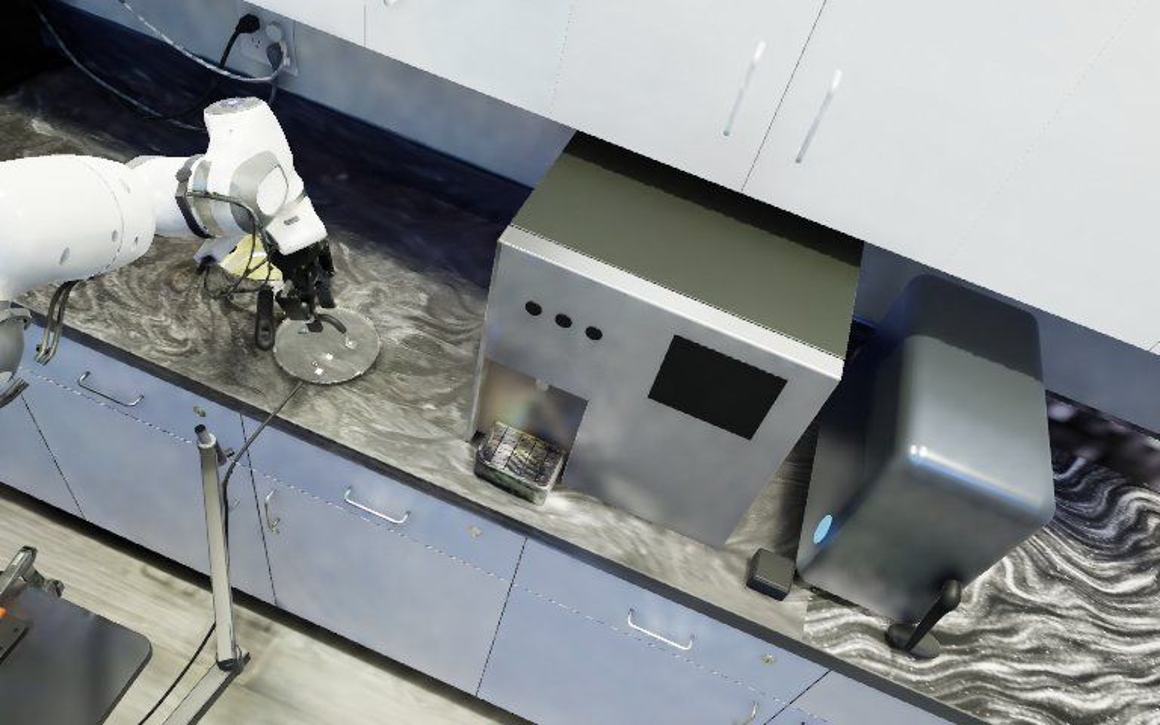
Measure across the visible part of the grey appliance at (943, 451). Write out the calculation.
Actual span ~ 48.3 cm
Endpoints: (841, 596), (1036, 320)
Span in the image = sqrt((1036 - 841)**2 + (596 - 320)**2) = 338 px
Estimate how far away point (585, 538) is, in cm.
115.4
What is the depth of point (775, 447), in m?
0.99
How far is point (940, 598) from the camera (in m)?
1.04
